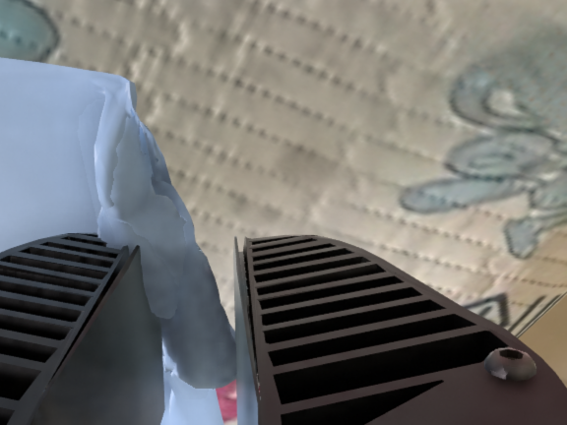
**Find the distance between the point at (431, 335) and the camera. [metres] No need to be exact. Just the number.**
0.07

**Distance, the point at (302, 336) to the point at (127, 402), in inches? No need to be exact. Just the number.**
1

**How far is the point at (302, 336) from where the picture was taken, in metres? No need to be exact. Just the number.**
0.07

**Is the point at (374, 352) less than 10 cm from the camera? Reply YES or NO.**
YES.

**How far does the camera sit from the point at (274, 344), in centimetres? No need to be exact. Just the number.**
7

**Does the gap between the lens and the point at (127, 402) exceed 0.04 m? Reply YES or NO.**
YES.

